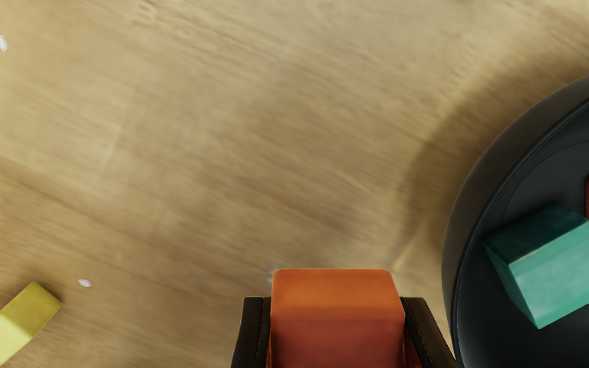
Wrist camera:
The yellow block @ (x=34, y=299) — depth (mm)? 216 millimeters
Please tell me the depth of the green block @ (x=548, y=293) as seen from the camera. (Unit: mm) 196 millimeters
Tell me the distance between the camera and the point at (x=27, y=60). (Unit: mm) 191 millimeters
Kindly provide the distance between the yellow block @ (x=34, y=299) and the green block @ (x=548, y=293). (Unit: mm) 236 millimeters
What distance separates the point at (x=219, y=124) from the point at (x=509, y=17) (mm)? 132 millimeters
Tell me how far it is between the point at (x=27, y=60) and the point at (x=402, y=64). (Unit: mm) 160 millimeters
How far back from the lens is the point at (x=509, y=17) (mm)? 189 millimeters
